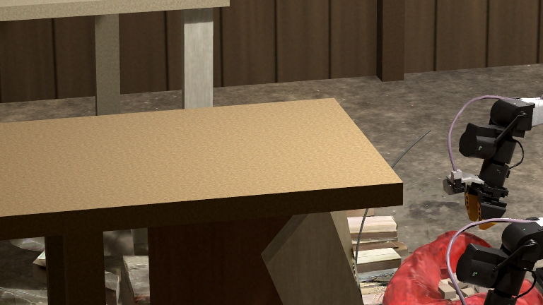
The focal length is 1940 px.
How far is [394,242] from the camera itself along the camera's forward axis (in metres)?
4.454

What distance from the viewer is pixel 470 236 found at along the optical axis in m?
4.280

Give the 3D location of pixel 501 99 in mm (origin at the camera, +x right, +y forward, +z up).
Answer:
(499, 4203, 116)

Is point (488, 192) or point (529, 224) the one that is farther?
point (488, 192)

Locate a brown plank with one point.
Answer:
(401, 251)

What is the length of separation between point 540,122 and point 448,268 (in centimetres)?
71.0

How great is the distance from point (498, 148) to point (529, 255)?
2.021 feet

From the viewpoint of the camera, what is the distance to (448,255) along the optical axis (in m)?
3.625

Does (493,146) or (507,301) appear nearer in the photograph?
(507,301)

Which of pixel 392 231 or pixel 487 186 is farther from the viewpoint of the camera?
pixel 392 231

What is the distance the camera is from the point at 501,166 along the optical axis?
13.707ft

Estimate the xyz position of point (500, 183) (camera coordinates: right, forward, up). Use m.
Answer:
(0.494, 4.191, -0.068)

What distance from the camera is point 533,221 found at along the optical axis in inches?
143.24

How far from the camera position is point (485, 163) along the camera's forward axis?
13.751 feet

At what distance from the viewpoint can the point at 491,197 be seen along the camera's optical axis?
4167 millimetres

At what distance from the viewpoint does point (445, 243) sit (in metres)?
4.288

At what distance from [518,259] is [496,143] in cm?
60.0

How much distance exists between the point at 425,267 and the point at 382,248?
0.191 m
